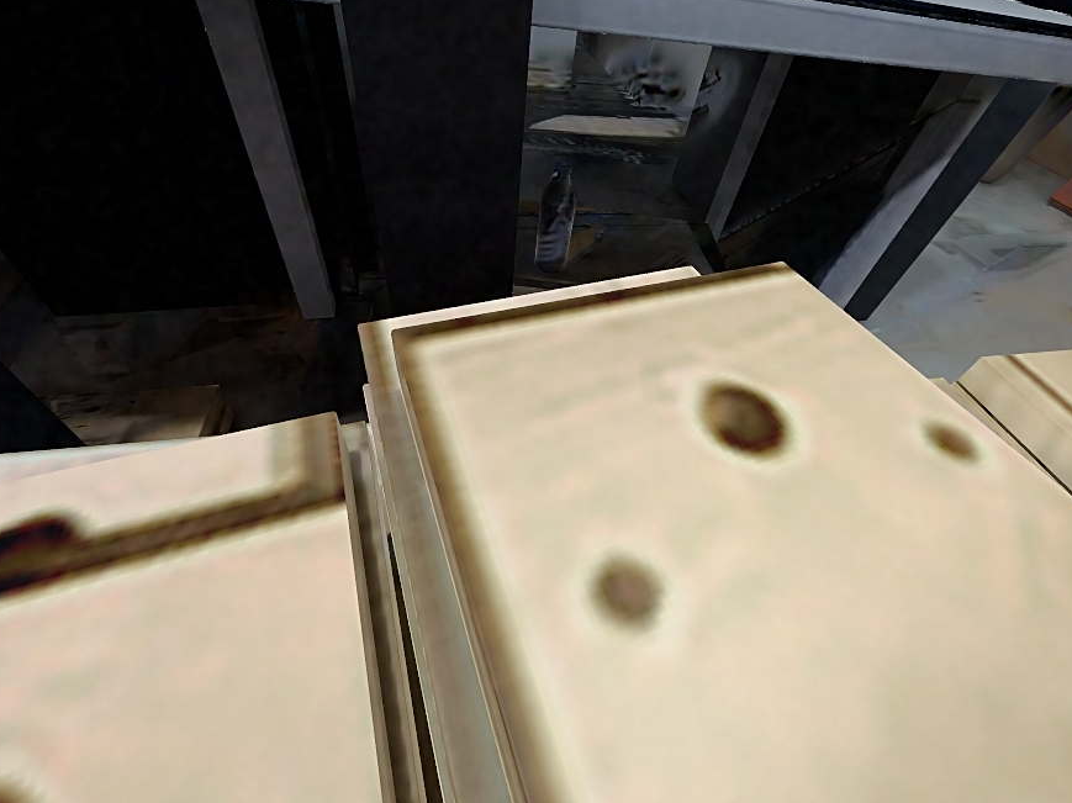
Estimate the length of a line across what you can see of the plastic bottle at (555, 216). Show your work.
Real size ≈ 19.7 cm
Endpoints: (546, 273), (562, 175)
Size in the image = √((562 - 546)² + (273 - 175)²) = 99 px
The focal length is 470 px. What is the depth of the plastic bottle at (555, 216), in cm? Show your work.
Depth = focal length × real size / size in the image = 470 × 19.7 / 99 = 93.5 cm
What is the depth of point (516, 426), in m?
0.068
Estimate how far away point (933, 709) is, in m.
0.050
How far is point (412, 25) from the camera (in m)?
0.361
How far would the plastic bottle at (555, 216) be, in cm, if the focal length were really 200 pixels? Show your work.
Depth = focal length × real size / size in the image = 200 × 19.7 / 99 = 39.8 cm
